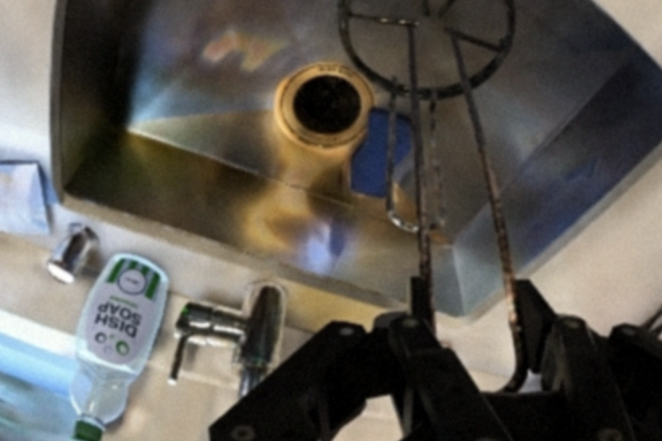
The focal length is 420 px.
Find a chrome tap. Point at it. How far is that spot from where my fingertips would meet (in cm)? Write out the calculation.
Where the fingertips would meet: pixel (467, 300), depth ≈ 17.1 cm
Chrome tap: pixel (244, 340), depth ≈ 43.9 cm
Forward = object depth − fingertip depth = 43.9 − 17.1 = 26.8 cm
Right of the fingertips ≈ -18.8 cm
Down from the fingertips ≈ 6.3 cm
Total distance = √(forward² + right² + down²) = √(26.8² + (-18.8)² + 6.3²) = 33.3 cm
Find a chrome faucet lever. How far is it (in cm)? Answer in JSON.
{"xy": [196, 315], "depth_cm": 42.6}
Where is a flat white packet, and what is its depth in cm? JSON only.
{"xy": [12, 186], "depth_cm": 32.7}
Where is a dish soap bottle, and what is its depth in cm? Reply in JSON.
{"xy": [123, 325], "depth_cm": 39.1}
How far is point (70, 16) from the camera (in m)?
0.250
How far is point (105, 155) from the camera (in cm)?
45.1
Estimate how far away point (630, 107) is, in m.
0.412
